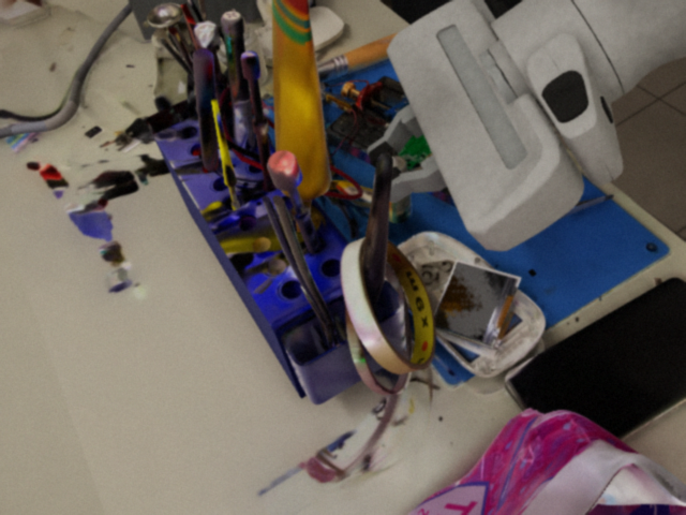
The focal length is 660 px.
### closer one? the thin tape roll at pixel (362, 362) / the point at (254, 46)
thin tape roll at pixel (362, 362)

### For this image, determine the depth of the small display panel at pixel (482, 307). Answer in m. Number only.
0.476

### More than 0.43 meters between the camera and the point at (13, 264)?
Yes.

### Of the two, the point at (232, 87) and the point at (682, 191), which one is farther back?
point at (682, 191)

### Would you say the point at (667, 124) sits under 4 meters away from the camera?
Yes.

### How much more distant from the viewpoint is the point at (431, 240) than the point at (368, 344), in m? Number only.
0.128

